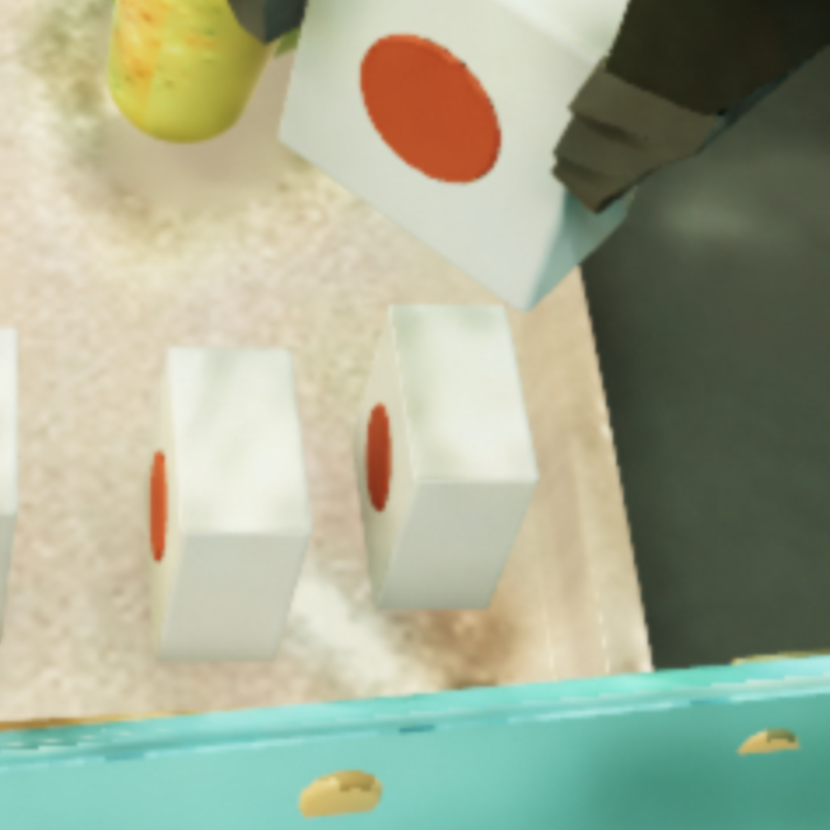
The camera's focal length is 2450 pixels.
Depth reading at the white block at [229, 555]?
~0.374 metres
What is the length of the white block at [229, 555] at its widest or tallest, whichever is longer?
~0.051 metres
